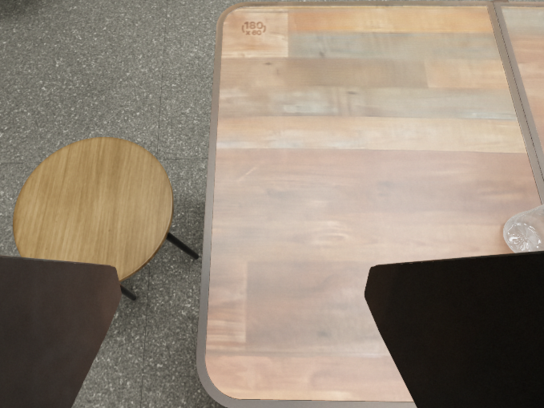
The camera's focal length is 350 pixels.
- Q: distance between pixel x=59, y=111 and the stool located at x=104, y=190? Don't use digits.
- seven hundred seventy-five millimetres
- how far pixel x=115, y=387 from pixel x=155, y=52
Don't use digits.
- one thousand two hundred twenty millimetres
- How much distance separates the camera from the stool located at x=104, y=190? Don't use digits.
- seven hundred nineteen millimetres
